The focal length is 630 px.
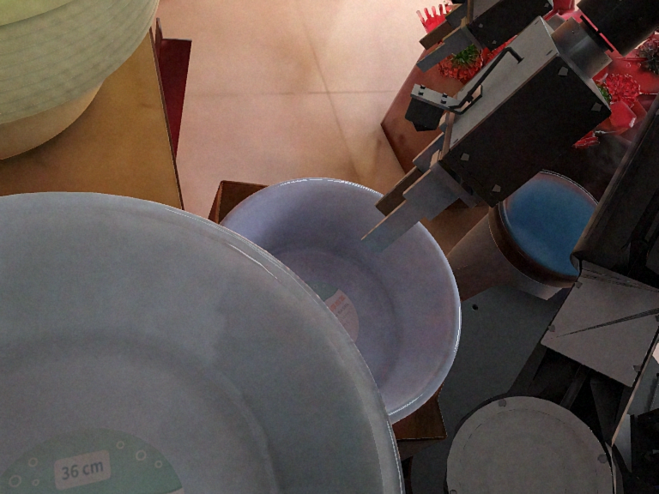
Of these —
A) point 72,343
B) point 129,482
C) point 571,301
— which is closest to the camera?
point 571,301

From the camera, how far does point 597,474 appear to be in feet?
0.90

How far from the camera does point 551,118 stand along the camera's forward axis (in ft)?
1.11

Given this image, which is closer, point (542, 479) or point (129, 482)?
point (542, 479)

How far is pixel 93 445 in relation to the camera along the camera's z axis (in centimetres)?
43.5

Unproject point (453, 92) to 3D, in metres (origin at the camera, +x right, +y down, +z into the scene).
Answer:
(0.273, -0.342, 1.380)

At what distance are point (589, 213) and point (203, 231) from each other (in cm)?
101.8

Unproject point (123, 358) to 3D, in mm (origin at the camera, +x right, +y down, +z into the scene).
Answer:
(-155, 84, 471)

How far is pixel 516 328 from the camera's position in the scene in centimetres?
112.0

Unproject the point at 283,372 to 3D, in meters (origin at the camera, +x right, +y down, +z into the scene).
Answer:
(-0.031, 0.086, 0.428)

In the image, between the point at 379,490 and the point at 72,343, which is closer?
the point at 379,490

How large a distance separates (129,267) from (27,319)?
0.277ft

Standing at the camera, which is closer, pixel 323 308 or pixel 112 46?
pixel 323 308

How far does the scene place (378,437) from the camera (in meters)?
0.36

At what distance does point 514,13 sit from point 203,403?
54.3 centimetres

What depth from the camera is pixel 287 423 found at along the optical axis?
0.44 meters

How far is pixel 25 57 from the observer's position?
39.4 centimetres

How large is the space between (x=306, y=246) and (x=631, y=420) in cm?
61.3

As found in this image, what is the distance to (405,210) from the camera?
42.3 cm

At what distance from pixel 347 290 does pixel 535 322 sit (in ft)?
1.26

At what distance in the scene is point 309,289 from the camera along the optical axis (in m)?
0.40

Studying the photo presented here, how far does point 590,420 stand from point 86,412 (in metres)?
0.33

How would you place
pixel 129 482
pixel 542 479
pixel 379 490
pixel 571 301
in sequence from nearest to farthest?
1. pixel 542 479
2. pixel 571 301
3. pixel 379 490
4. pixel 129 482
